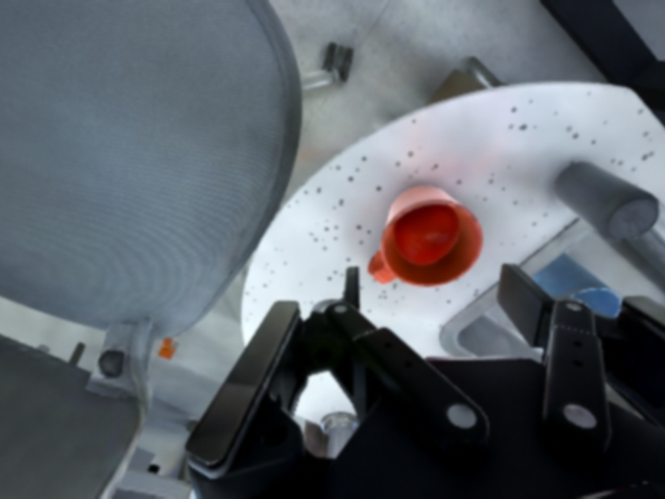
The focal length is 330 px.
Kindly provide the distance between point column 21, row 448 and point column 372, row 353.
(A) 0.41 metres (B) 0.79 metres (C) 1.49 metres (D) 2.83 metres
Answer:
A
Which lies at the greater depth: point column 316, row 474 or the small grey cylinder at column 611, row 205?
(A) point column 316, row 474 (B) the small grey cylinder at column 611, row 205
Answer:
B
Tell me how far into the scene point column 614, row 254 sits, measured from the camera.
(A) 0.30 metres (B) 0.52 metres
Answer:
A
Is distance camera to point column 380, row 351 smaller than 0.18 metres?
(A) No (B) Yes
Answer:
B
Is point column 421, row 220 at a shallower depth than point column 175, row 16?
(A) No (B) Yes
Answer:
B
